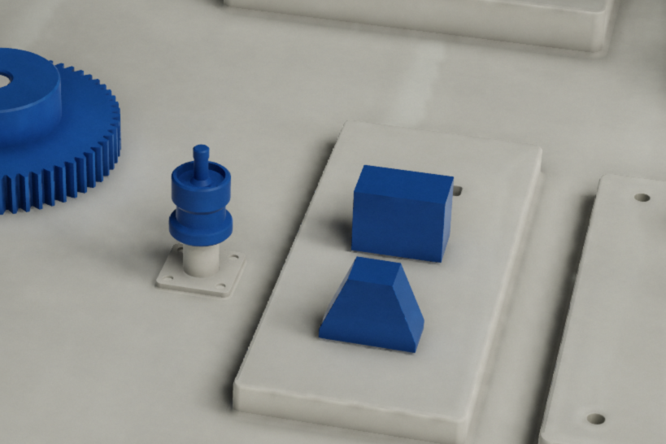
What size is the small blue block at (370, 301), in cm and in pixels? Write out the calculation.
Actual size ~ 1.9 cm
Opposite edges: (333, 296), (420, 309)
Size in pixels = sqrt((420 - 333)**2 + (309 - 296)**2) = 88 px
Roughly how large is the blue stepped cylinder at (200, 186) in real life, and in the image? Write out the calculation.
Actual size ~ 2.3 cm
Opposite edges: (200, 143), (200, 246)
Size in pixels = 246 - 143 = 103 px
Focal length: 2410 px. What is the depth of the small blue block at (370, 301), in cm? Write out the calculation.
Depth = focal length * actual size / size in pixels = 2410 * 1.9 / 88 = 52.0 cm
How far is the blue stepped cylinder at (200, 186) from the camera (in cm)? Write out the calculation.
Depth = focal length * actual size / size in pixels = 2410 * 2.3 / 103 = 53.8 cm
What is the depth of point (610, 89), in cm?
63.6
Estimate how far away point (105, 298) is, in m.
0.550
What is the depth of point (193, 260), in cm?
55.2
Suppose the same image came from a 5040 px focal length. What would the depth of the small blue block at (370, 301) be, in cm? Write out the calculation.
Depth = focal length * actual size / size in pixels = 5040 * 1.9 / 88 = 108.8 cm
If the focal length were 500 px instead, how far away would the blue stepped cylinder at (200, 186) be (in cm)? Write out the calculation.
Depth = focal length * actual size / size in pixels = 500 * 2.3 / 103 = 11.2 cm
